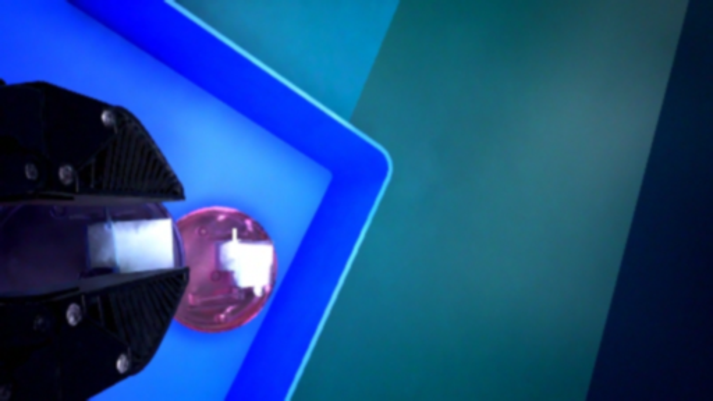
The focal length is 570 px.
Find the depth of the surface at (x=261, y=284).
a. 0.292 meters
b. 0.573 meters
a.
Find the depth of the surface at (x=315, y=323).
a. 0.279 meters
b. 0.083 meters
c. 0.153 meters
a.
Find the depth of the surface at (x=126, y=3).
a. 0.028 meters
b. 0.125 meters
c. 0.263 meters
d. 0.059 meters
c.
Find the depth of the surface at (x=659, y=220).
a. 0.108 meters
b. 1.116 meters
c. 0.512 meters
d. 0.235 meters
c.
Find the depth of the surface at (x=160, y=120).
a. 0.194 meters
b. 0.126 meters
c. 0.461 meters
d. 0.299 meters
d.
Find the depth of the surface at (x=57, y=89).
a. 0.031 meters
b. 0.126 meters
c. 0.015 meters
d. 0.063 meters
b.
